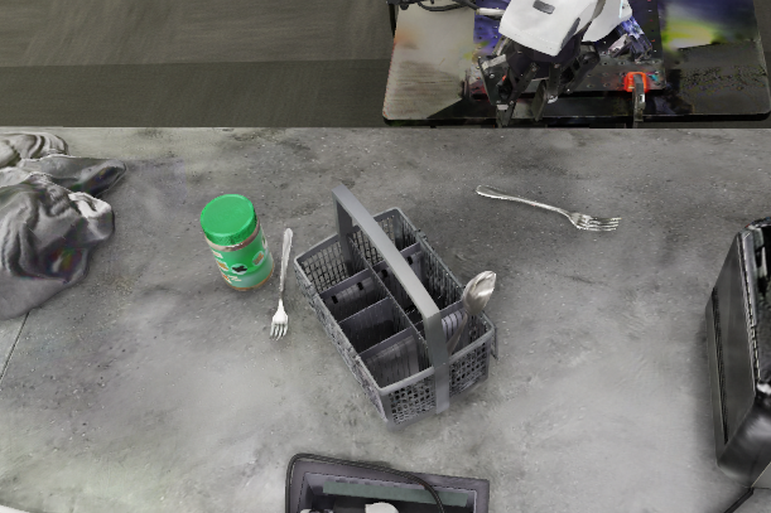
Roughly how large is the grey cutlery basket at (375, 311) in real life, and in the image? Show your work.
True size ≈ 26.3 cm
Edges: (334, 217), (456, 400)
Apparent size = √((456 − 334)² + (400 − 217)²) = 220 px
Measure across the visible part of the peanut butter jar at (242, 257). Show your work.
True size ≈ 7.2 cm
Edges: (218, 266), (268, 248)
Apparent size = √((268 − 218)² + (266 − 248)²) = 53 px
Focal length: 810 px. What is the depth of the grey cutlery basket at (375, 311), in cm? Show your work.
Depth = focal length × true size / apparent size = 810 × 26.3 / 220 = 96.8 cm
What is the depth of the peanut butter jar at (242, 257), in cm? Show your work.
Depth = focal length × true size / apparent size = 810 × 7.2 / 53 = 110.0 cm
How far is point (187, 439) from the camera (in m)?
1.010
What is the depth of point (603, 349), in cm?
98.0
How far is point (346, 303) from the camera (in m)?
0.988
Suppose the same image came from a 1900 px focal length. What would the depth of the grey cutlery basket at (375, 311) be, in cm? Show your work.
Depth = focal length × true size / apparent size = 1900 × 26.3 / 220 = 227.1 cm
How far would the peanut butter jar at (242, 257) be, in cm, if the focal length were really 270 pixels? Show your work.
Depth = focal length × true size / apparent size = 270 × 7.2 / 53 = 36.7 cm
